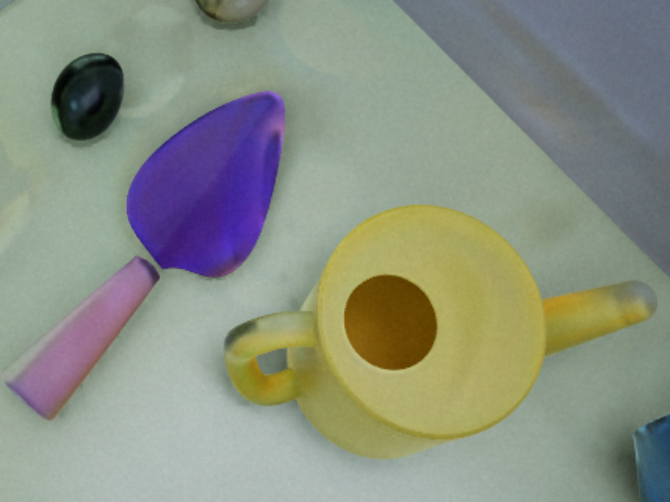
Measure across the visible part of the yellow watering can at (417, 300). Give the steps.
True size ≈ 9.6 cm
Opposite edges: (363, 222), (501, 420)
Size in pixels = √((501 − 363)² + (420 − 222)²) = 241 px
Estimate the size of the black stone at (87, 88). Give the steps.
True size ≈ 4.8 cm
Opposite edges: (87, 53), (87, 140)
Size in pixels = 140 − 53 = 87 px
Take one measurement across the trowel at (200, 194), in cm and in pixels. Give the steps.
True size ≈ 9.5 cm
Opposite edges: (185, 270), (218, 106)
Size in pixels = √((218 − 185)² + (270 − 106)²) = 167 px
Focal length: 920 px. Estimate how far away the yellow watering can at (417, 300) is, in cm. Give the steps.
Distance from the camera = focal length × true size ÷ size in pixels = 920 × 9.6 ÷ 241 = 36.6 cm
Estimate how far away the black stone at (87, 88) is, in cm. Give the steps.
Distance from the camera = focal length × true size ÷ size in pixels = 920 × 4.8 ÷ 87 = 50.8 cm
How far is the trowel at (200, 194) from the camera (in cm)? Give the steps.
Distance from the camera = focal length × true size ÷ size in pixels = 920 × 9.5 ÷ 167 = 52.3 cm
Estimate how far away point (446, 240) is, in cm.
38.5
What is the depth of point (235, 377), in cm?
43.6
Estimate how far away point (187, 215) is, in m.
0.502
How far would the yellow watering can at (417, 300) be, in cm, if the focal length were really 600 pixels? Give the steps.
Distance from the camera = focal length × true size ÷ size in pixels = 600 × 9.6 ÷ 241 = 23.9 cm
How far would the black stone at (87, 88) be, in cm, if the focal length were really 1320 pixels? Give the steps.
Distance from the camera = focal length × true size ÷ size in pixels = 1320 × 4.8 ÷ 87 = 72.8 cm
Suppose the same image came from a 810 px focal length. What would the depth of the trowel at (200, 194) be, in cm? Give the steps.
Distance from the camera = focal length × true size ÷ size in pixels = 810 × 9.5 ÷ 167 = 46.1 cm
